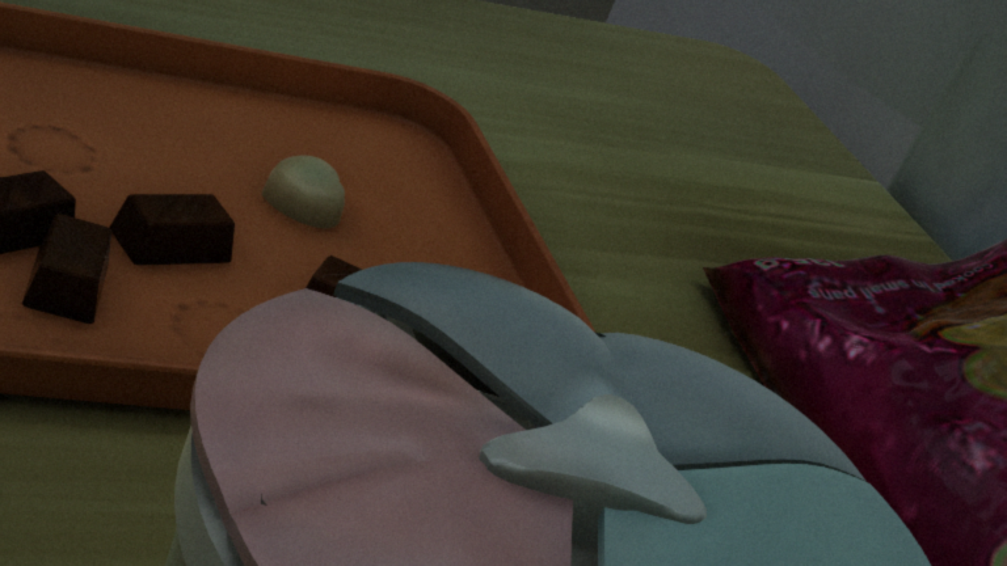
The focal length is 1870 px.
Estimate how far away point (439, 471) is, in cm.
30.4
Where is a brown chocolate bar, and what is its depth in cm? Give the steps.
Pixel: (181, 231)
Edge pixels: (171, 194), (171, 264)
Size in the image = 264 - 194 = 70 px
True size ≈ 2.5 cm
Distance from the camera = focal length * true size / size in the image = 1870 * 2.5 / 70 = 66.8 cm
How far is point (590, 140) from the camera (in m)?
0.828
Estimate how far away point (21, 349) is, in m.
0.521
